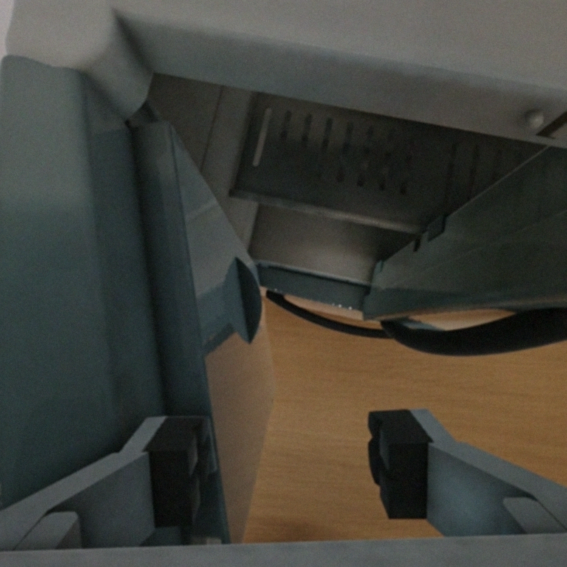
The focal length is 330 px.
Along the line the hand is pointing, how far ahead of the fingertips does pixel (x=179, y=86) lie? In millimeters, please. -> 86
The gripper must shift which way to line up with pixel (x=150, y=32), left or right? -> left
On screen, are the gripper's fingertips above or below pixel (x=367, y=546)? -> above
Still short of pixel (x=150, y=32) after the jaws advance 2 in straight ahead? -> no
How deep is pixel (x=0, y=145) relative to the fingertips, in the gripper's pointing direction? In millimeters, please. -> 8
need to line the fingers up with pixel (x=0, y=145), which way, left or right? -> left
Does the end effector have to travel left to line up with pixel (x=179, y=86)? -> yes
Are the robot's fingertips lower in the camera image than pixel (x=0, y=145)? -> yes
